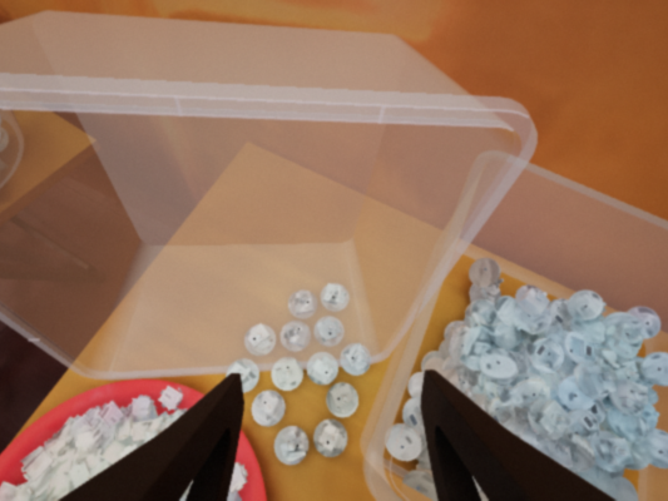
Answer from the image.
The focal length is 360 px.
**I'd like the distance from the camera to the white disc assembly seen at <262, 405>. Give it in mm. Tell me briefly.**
The camera is separated from the white disc assembly seen at <262, 405> by 336 mm.

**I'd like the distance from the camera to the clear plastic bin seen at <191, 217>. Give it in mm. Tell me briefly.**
The camera is separated from the clear plastic bin seen at <191, 217> by 367 mm.

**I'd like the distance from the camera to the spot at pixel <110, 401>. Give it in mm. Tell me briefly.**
The camera is separated from the spot at pixel <110, 401> by 306 mm.

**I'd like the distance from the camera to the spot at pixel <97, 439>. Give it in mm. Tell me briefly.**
The camera is separated from the spot at pixel <97, 439> by 296 mm.

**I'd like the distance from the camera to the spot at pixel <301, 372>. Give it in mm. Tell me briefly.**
The camera is separated from the spot at pixel <301, 372> by 361 mm.

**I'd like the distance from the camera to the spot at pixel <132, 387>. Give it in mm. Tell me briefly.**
The camera is separated from the spot at pixel <132, 387> by 320 mm.

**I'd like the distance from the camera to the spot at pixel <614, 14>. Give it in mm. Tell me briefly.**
The camera is separated from the spot at pixel <614, 14> by 230 mm.

